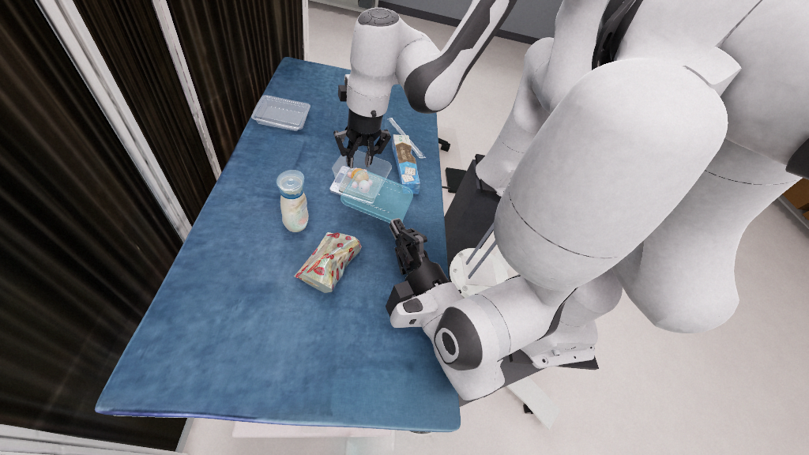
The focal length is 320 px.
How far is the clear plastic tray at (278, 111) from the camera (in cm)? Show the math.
Physical size: about 15.2 cm
Edge pixels: (255, 107), (306, 118)
Apparent size = sqrt((306 - 255)^2 + (118 - 107)^2) = 52 px
Depth = focal length * physical size / apparent size = 320 * 15.2 / 52 = 93.5 cm
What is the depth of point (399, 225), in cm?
63.6
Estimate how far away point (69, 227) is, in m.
0.514
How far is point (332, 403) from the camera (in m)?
0.556
